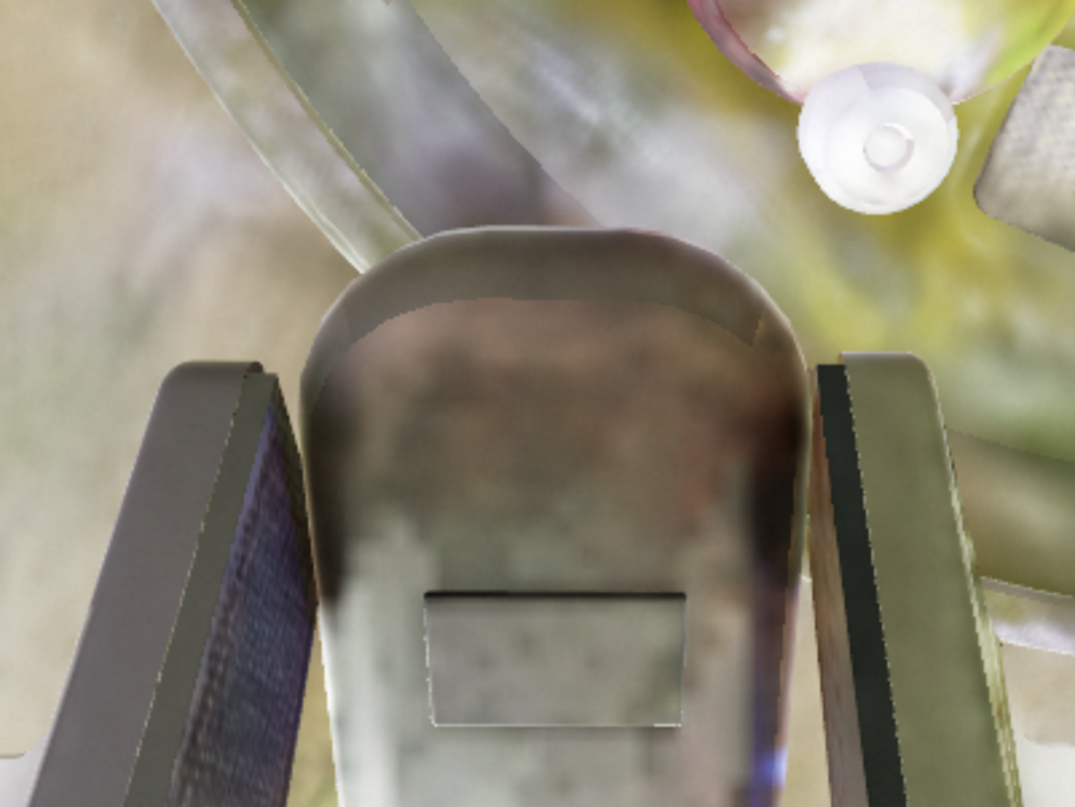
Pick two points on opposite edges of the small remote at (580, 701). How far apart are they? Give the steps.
True size ≈ 3.5 cm
Endpoints: (327, 701), (790, 701)
Apparent size = 790 - 327 = 463 px
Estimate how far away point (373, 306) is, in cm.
9.5
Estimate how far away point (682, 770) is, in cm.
11.0
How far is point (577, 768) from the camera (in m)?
0.109
